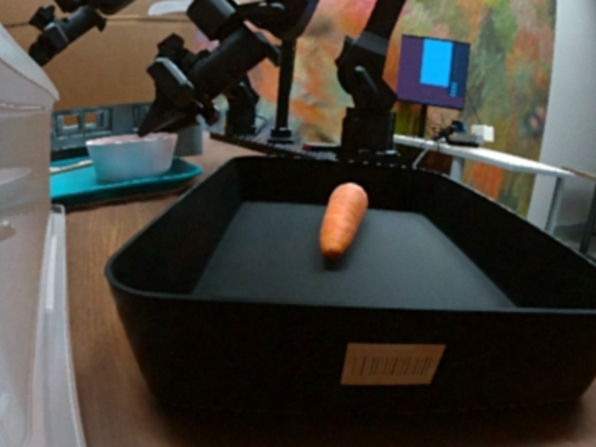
1. How far is the black tray bin @ 430,288 from me, looking through this camera?
Roughly 7.5 inches.
2. Please tell me the depth of the orange carrot @ 348,222 as seen from the camera.
Roughly 9.3 inches.
3. depth from camera for the surface at 52,154
Roughly 21.4 inches.
4. How far is the pink bowl @ 120,165 from where the picture was taken?
Roughly 16.0 inches.
